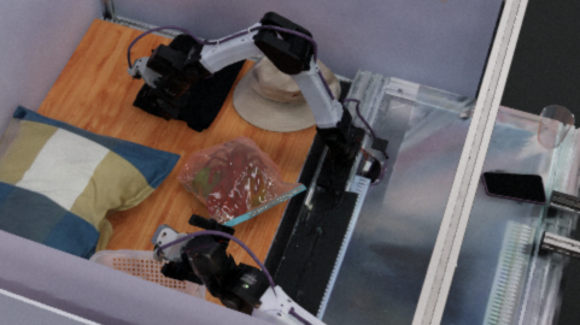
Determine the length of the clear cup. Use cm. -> 11 cm.
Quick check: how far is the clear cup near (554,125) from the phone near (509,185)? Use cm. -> 22 cm.
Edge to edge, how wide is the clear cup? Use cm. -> 8 cm.
